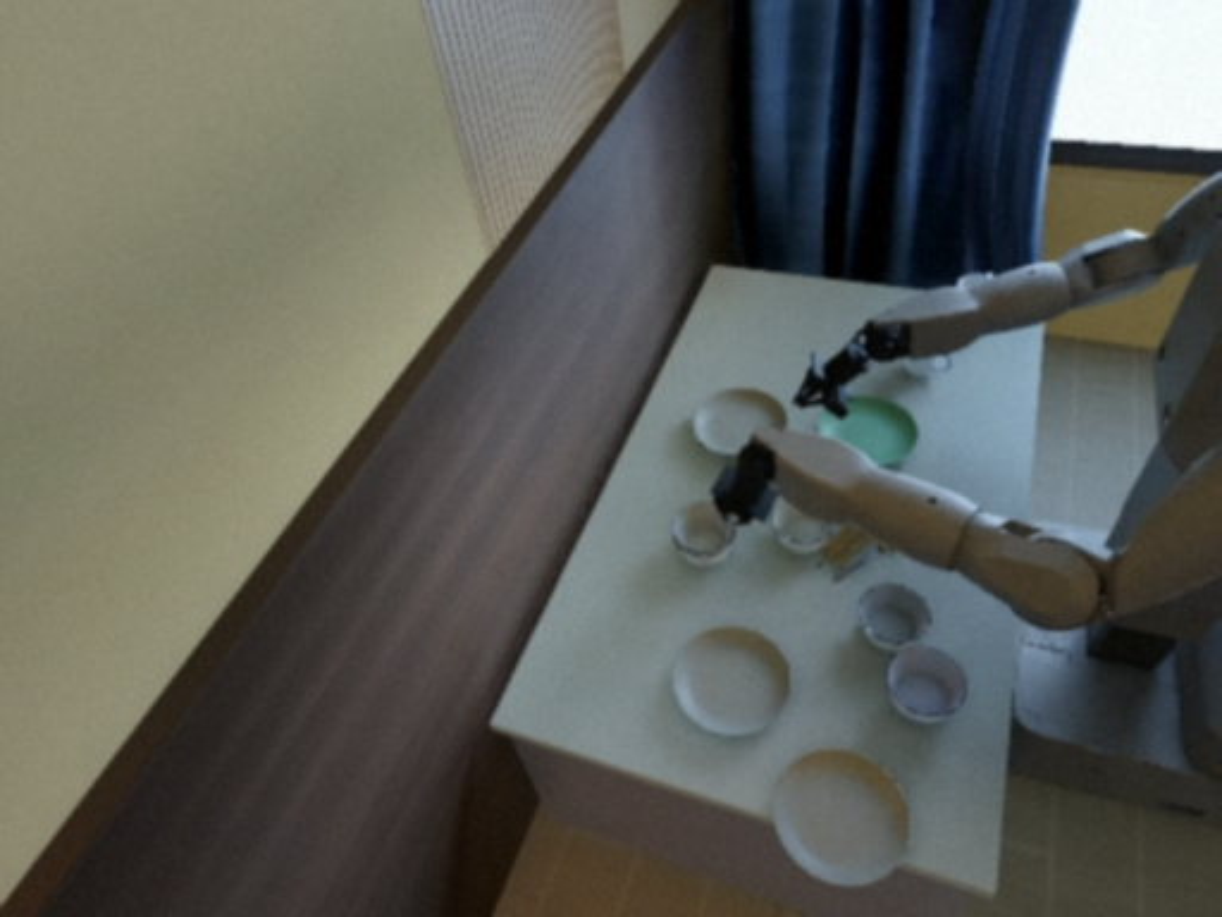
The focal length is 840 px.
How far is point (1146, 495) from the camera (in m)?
1.37
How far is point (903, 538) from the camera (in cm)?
112.5
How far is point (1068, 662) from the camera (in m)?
1.60
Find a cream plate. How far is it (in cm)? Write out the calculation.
Location: (729, 681)
Edges: (671, 680), (791, 680)
Apparent size = 791 - 671 = 120 px
Physical size ≈ 19.5 cm
Depth = focal length × physical size / apparent size = 840 × 19.5 / 120 = 136.5 cm
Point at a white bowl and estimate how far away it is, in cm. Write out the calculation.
Location: (896, 617)
Edges: (867, 590), (917, 639)
Apparent size = √((917 - 867)² + (639 - 590)²) = 70 px
Physical size ≈ 11.3 cm
Depth = focal length × physical size / apparent size = 840 × 11.3 / 70 = 135.6 cm
